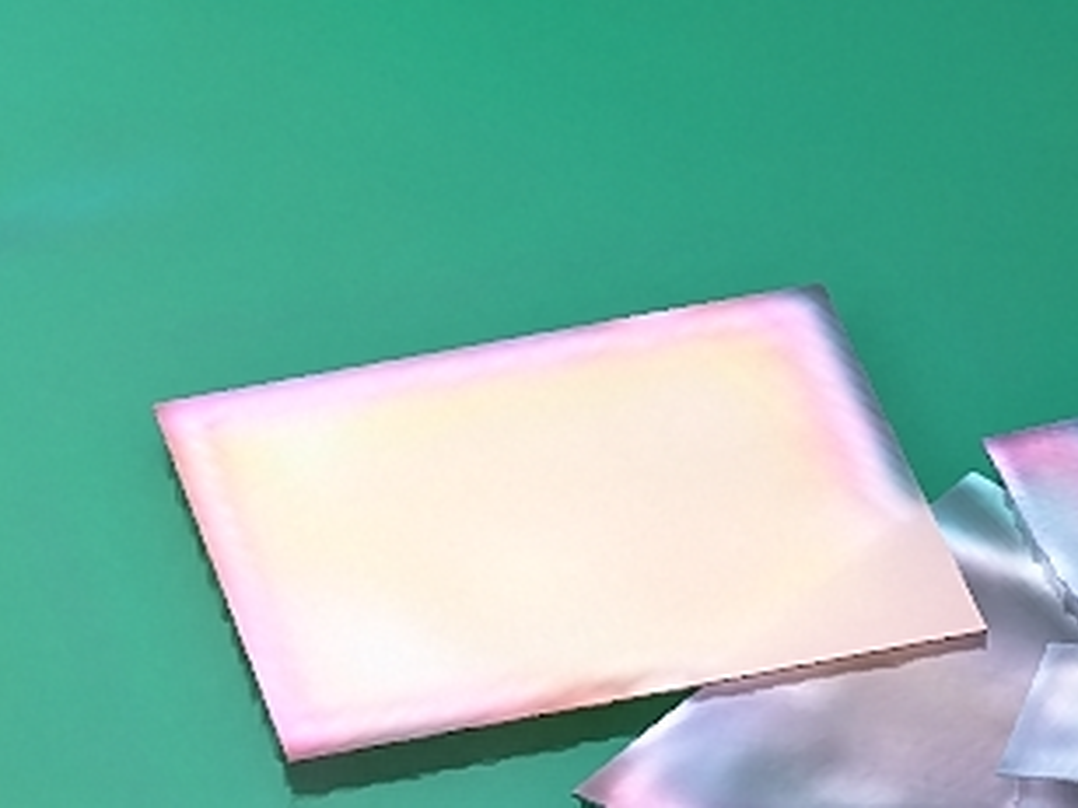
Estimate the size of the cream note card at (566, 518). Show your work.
Real size ≈ 5.4 cm
Edges: (221, 584), (906, 454)
Size in the image = √((906 - 221)² + (584 - 454)²) = 697 px
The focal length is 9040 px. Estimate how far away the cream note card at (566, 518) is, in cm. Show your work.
Depth = focal length × real size / size in the image = 9040 × 5.4 / 697 = 70.0 cm
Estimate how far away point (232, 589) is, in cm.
68.3
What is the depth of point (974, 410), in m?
0.700
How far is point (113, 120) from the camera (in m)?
0.729
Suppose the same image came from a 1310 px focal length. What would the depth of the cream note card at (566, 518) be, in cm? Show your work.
Depth = focal length × real size / size in the image = 1310 × 5.4 / 697 = 10.1 cm
